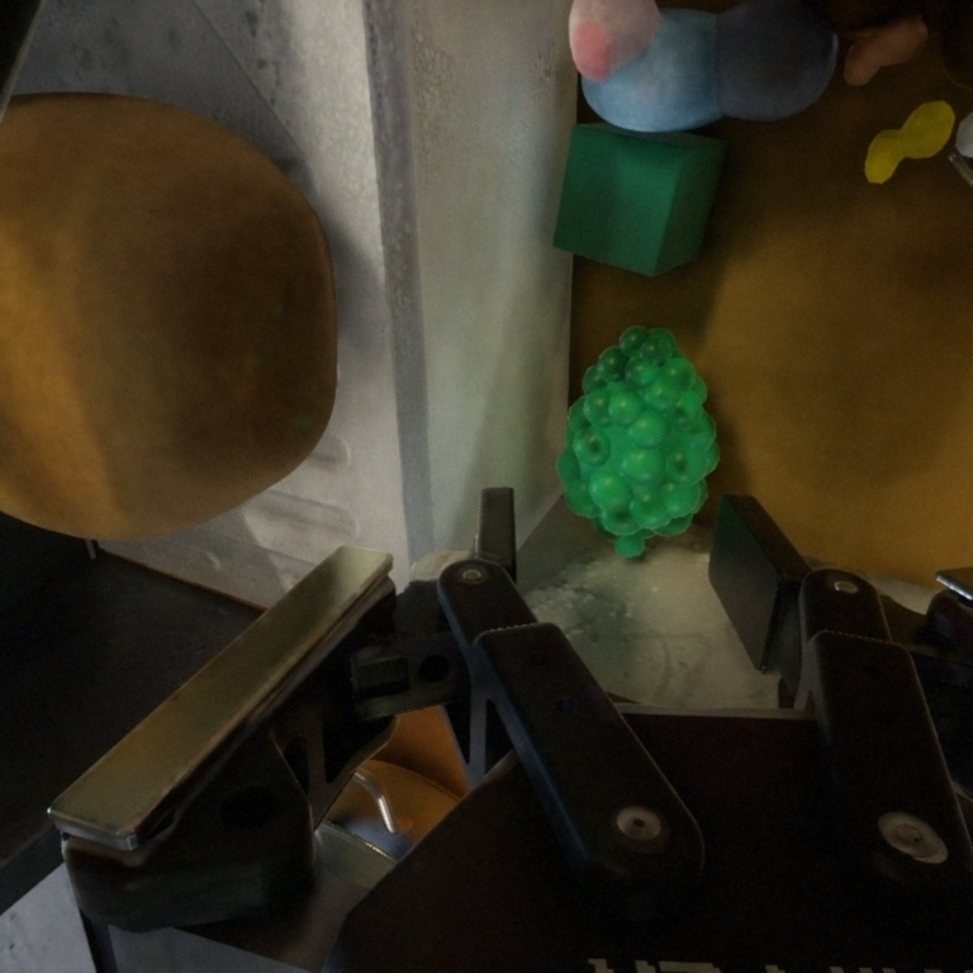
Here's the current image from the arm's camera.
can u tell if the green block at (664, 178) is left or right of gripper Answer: right
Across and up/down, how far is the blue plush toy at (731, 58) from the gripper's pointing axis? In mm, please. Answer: right by 19 millimeters and up by 94 millimeters
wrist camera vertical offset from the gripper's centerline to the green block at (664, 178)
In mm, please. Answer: up by 72 millimeters
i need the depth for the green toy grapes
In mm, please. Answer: 198 millimeters
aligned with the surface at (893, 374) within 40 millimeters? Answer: no
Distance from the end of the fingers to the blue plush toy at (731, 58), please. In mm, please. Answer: 96 millimeters
